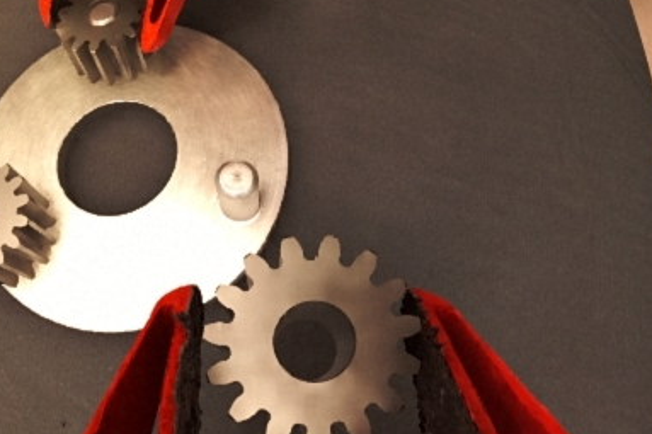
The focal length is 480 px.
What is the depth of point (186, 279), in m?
0.165
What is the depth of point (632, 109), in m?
0.217
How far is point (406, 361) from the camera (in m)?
0.084
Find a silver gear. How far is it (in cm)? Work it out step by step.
Pixel: (329, 303)
Edge pixels: (217, 348), (398, 341)
Size in pixels = √((398 - 217)² + (348 - 341)²) = 181 px
Actual size ≈ 3.5 cm
Distance from the camera = focal length · actual size / size in pixels = 480 · 3.5 / 181 = 9.3 cm
